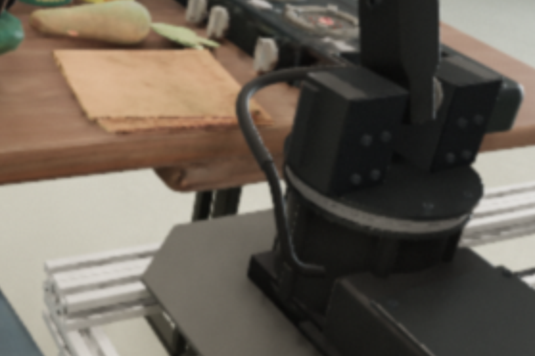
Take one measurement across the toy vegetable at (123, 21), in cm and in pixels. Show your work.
True size ≈ 4.2 cm
Edges: (122, 43), (125, 0)
Size in pixels = sqrt((125 - 122)^2 + (43 - 0)^2) = 43 px
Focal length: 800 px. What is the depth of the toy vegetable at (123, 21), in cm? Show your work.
Distance from the camera = focal length * true size / size in pixels = 800 * 4.2 / 43 = 78.1 cm
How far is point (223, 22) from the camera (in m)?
0.837
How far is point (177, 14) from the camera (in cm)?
90.9
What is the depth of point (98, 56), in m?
0.741
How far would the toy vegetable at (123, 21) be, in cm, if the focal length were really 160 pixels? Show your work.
Distance from the camera = focal length * true size / size in pixels = 160 * 4.2 / 43 = 15.6 cm
